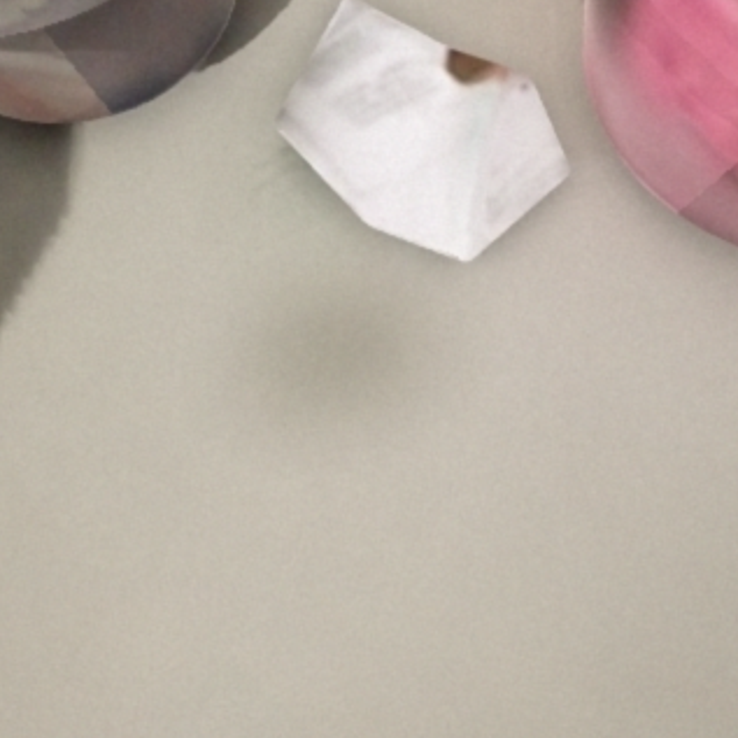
i need the depth for the small white block located at [471, 147]
(A) 30.6 cm
(B) 20.1 cm
(C) 13.2 cm
(D) 8.7 cm
C
Straight-line distance, the small white block located at [471, 147] to the surface at [538, 152]?
(A) 1.7 cm
(B) 3.5 cm
A
What depth does the camera see the surface at [492, 187] at?
(A) 7.6 cm
(B) 13.1 cm
B
What's farther from the viewpoint: the surface at [105, 43] or the surface at [650, 89]?
(A) the surface at [105, 43]
(B) the surface at [650, 89]
A
How far away does the surface at [152, 5] sit from the point where this was shot?
(A) 12.4 cm
(B) 25.9 cm
(C) 5.9 cm
(D) 2.8 cm
A
Roughly how far is the surface at [492, 187] from the surface at [152, 5] in the actual scene?
(A) 12.8 cm
(B) 5.6 cm
(C) 8.4 cm
(D) 19.4 cm
C
Compute the depth of the surface at [538, 152] in camera coordinates.
(A) 26.2 cm
(B) 13.3 cm
B
What's the z-distance of the surface at [636, 115] from the camera?
(A) 6.6 cm
(B) 3.8 cm
(C) 2.2 cm
(D) 11.4 cm
D
